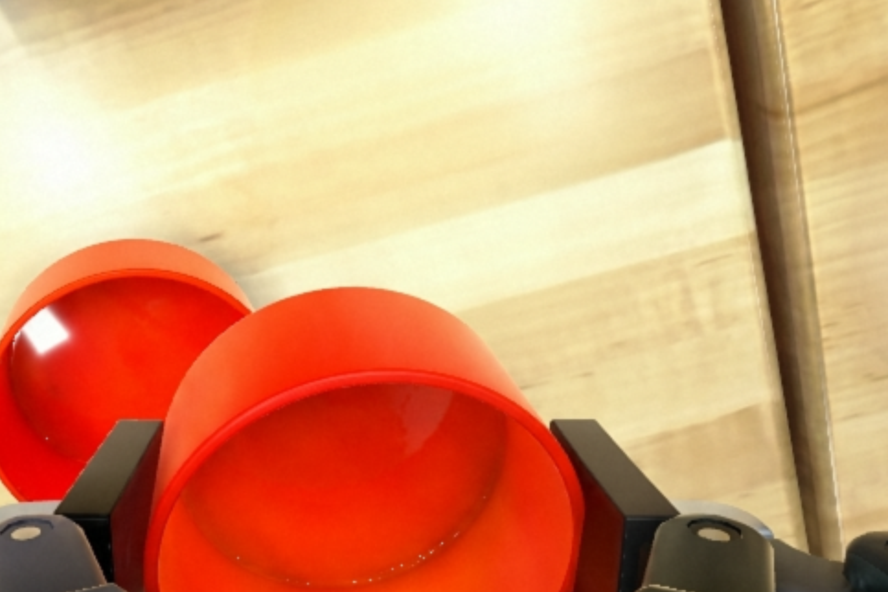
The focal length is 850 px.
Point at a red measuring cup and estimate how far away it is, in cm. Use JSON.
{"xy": [381, 418], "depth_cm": 14.4}
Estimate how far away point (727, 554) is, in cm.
8.8
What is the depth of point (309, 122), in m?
0.232
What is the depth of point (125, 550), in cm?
11.0
